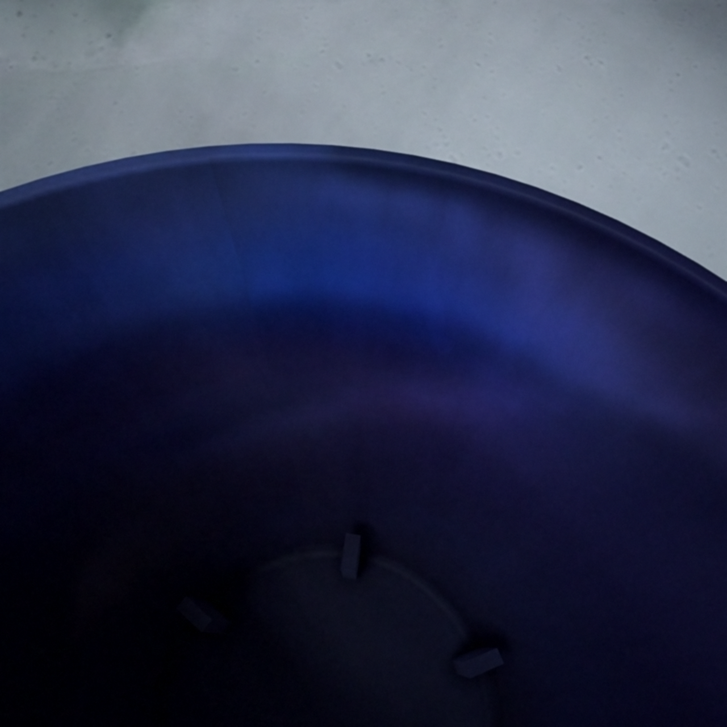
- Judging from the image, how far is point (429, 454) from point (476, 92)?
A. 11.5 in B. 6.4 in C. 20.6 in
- B
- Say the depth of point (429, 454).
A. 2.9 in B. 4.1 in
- A
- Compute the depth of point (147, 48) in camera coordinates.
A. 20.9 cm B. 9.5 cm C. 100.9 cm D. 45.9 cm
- A
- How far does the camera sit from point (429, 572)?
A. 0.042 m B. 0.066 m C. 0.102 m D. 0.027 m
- C
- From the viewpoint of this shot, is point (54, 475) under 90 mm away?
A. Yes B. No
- A
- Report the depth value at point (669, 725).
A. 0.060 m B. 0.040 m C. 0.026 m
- A
